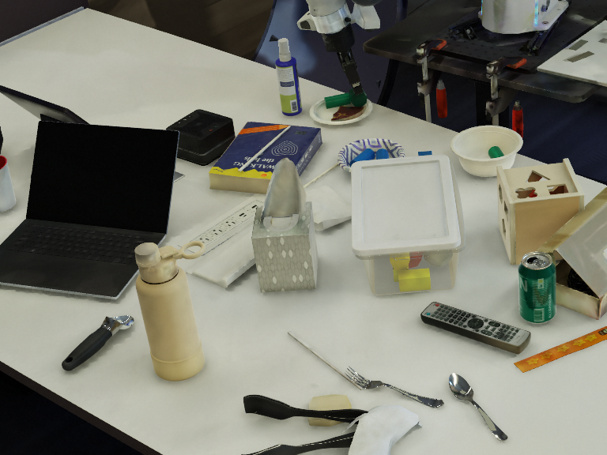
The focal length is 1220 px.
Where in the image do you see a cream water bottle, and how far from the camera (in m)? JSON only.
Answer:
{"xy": [156, 283], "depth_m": 2.068}

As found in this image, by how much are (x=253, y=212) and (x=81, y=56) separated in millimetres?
1067

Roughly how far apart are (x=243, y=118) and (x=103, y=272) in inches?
27.17

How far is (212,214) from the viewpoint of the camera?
263.3 cm

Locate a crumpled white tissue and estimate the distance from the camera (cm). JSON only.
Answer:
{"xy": [391, 420], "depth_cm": 196.5}

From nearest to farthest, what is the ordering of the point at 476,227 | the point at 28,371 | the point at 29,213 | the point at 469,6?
the point at 28,371
the point at 476,227
the point at 29,213
the point at 469,6

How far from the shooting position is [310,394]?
2.094 m

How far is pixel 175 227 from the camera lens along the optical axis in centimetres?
260.6

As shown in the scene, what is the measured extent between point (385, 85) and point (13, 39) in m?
1.150

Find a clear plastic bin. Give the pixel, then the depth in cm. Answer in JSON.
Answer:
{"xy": [444, 268], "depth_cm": 226.2}

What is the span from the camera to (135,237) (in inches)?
100.85

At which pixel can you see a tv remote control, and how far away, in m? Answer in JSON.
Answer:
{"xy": [484, 333], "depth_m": 2.142}

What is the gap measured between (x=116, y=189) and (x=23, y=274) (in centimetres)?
27.4

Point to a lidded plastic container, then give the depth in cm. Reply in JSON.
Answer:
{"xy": [383, 208], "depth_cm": 234.9}

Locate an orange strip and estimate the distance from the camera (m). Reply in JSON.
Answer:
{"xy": [601, 333], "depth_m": 2.136}

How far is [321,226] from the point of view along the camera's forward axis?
2541 mm

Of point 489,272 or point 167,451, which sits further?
point 489,272

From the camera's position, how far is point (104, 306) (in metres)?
2.387

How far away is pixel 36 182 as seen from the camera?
267.9 centimetres

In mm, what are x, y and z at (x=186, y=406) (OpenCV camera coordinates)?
(-202, 308, 2105)

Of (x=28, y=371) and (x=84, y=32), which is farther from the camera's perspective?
(x=84, y=32)

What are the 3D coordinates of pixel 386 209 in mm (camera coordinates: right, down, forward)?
(158, -34, 2343)

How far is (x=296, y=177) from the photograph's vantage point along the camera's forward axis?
7.467 feet
